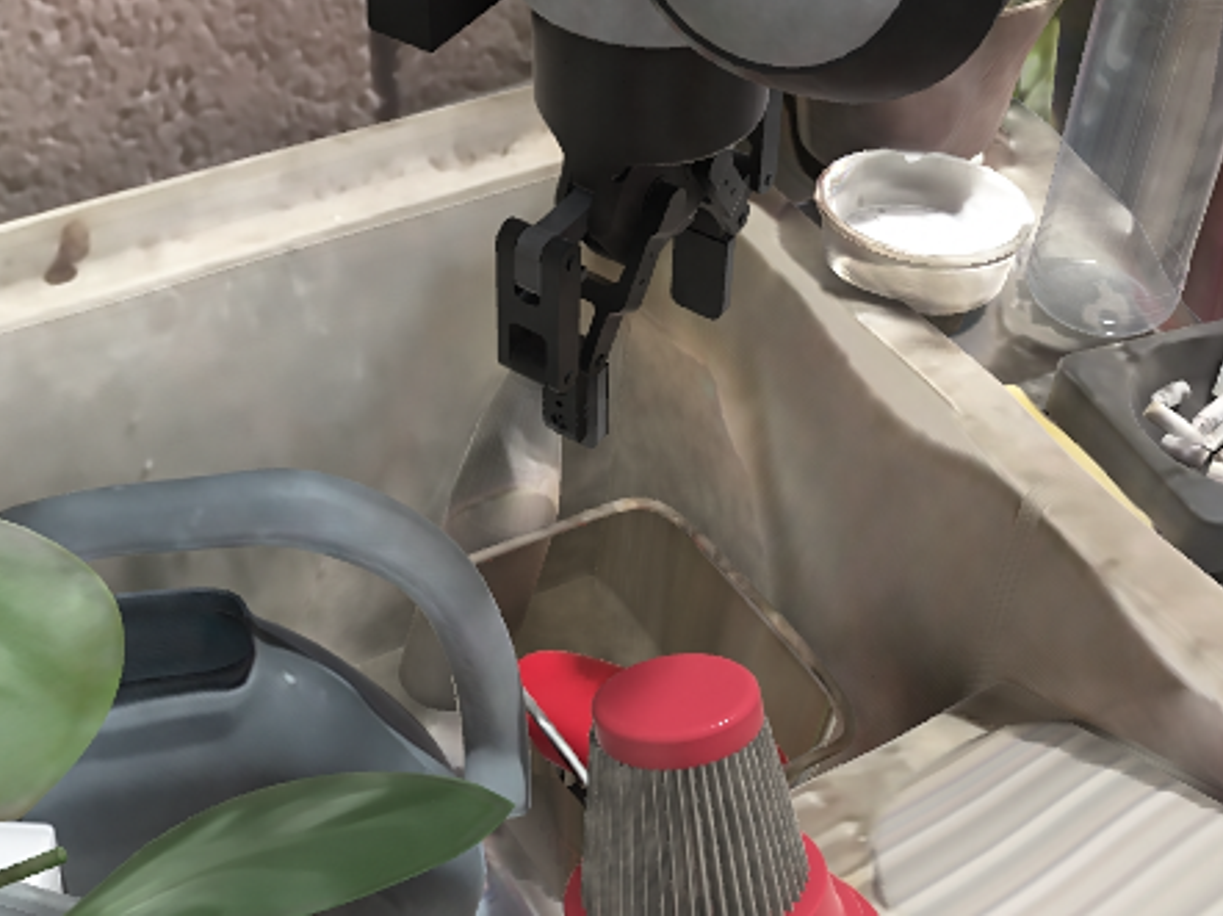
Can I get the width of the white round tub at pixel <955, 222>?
It measures about 3.1 inches.
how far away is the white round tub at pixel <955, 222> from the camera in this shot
Roughly 29.6 inches.
